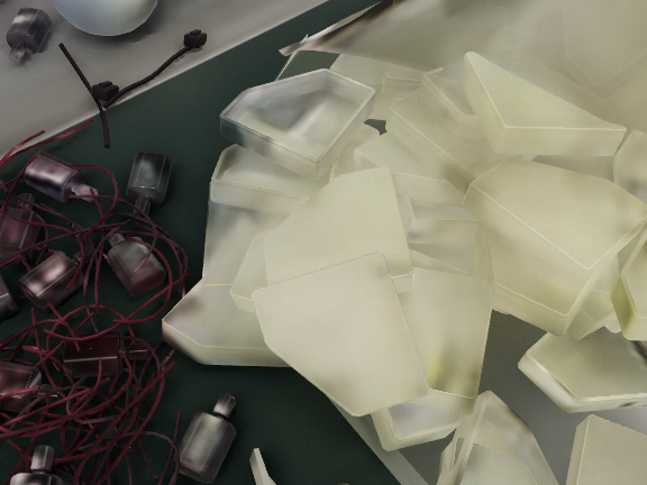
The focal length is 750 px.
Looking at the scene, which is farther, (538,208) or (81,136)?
(81,136)

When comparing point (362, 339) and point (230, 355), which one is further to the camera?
point (230, 355)

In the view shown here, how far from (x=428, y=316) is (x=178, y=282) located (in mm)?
93

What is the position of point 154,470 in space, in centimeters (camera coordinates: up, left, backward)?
(-7.6, 5.6, -24.9)

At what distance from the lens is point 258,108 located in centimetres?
30.2

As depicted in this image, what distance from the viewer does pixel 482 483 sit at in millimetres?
228

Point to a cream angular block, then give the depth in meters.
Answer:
[371,340], 0.232 meters

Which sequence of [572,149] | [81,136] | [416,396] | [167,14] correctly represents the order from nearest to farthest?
1. [416,396]
2. [572,149]
3. [81,136]
4. [167,14]

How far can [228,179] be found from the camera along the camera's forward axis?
0.29 metres

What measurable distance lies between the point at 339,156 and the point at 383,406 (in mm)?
121

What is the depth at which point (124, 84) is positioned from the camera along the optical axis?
344mm

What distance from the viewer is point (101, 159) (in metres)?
0.32

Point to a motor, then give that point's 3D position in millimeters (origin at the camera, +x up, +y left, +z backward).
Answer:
(193, 449), at (-67, 42, -241)

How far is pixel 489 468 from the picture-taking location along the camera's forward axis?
0.23 metres

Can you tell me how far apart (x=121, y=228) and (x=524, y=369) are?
16.5 cm

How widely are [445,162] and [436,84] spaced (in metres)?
0.03

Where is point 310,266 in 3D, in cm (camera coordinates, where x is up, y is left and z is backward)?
(-0.8, 0.4, -24.2)

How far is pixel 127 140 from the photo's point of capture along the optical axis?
0.33 meters

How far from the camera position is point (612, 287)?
25.0 centimetres
